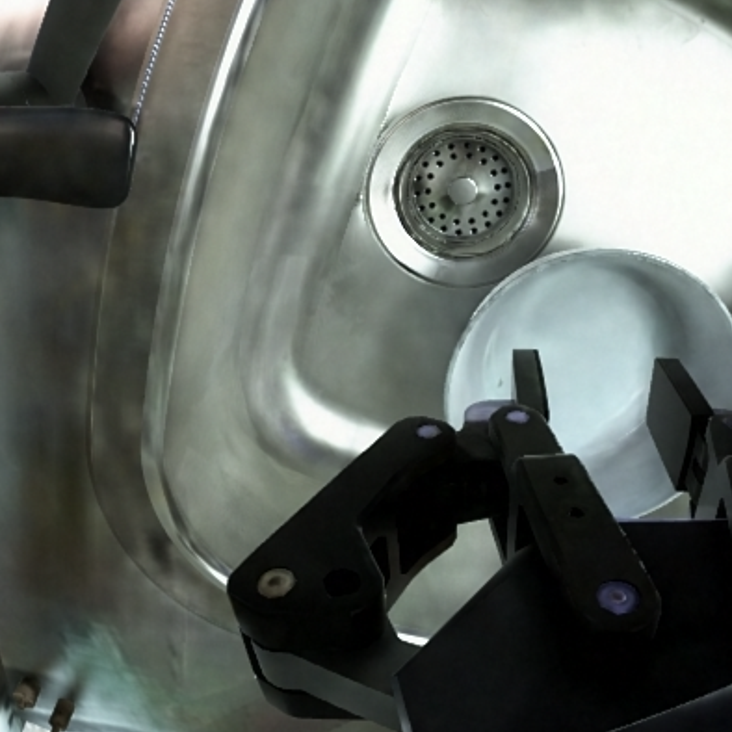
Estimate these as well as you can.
Let me know the depth of the tap lever at <47, 149>. 10.4 centimeters.
What distance is the sink strainer at <487, 194> from the camera at? 37.9 centimeters.
Guess how far the surface at <602, 350> is from the lens. 37.4 centimeters.
For the surface at <316, 394> and the surface at <223, 21>, whose distance to the camera is larger? The surface at <316, 394>.
Guess how far the surface at <17, 311> is from the lens. 24.4 centimeters.
How far is it from the tap lever at <47, 149> over to the surface at <418, 99>? 27.2 centimeters.
Check: the surface at <418, 99> nearer than 21 centimeters to camera? No.
